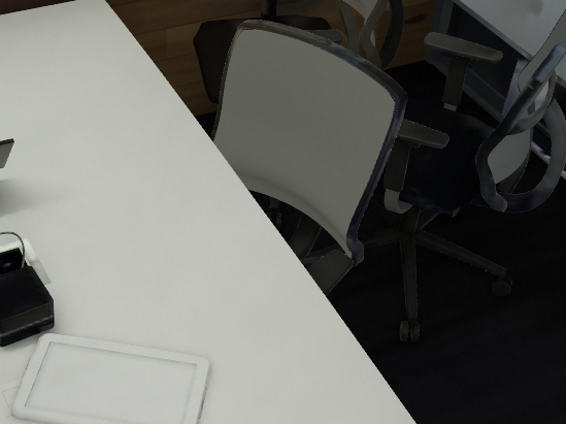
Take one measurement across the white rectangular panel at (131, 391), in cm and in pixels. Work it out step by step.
True size: about 34.1 cm
Edges: (22, 374), (203, 403)
Size in pixels = sqrt((203 - 22)^2 + (403 - 374)^2) = 183 px
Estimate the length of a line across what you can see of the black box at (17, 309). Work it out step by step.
True size: about 13.5 cm
Edges: (4, 273), (27, 337)
Size in pixels = sqrt((27 - 4)^2 + (337 - 273)^2) = 68 px
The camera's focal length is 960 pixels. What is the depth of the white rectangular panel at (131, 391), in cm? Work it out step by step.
Distance from the camera = focal length * true size / size in pixels = 960 * 34.1 / 183 = 178.9 cm
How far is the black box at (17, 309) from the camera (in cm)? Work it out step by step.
Distance from the camera = focal length * true size / size in pixels = 960 * 13.5 / 68 = 190.6 cm
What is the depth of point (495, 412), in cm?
273.7
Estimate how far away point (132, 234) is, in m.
2.10
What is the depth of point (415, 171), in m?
2.74
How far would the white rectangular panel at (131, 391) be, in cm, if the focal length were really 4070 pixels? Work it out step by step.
Distance from the camera = focal length * true size / size in pixels = 4070 * 34.1 / 183 = 758.4 cm
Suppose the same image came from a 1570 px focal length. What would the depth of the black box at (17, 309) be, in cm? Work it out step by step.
Distance from the camera = focal length * true size / size in pixels = 1570 * 13.5 / 68 = 311.7 cm
